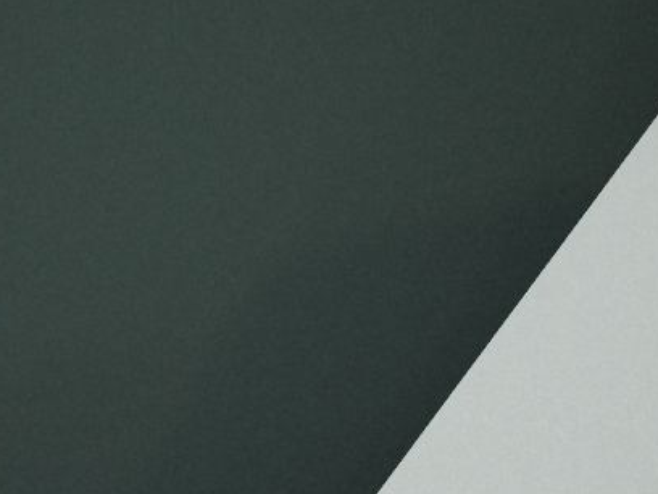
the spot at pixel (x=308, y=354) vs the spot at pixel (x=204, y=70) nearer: spot at pixel (x=204, y=70)
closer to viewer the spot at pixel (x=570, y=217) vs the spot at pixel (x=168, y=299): spot at pixel (x=168, y=299)
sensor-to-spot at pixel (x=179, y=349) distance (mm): 1185
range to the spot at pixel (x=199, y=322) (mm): 1175
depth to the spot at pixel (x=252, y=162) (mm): 1077
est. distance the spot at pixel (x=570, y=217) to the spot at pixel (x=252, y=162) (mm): 522
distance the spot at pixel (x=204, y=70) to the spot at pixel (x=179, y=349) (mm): 313
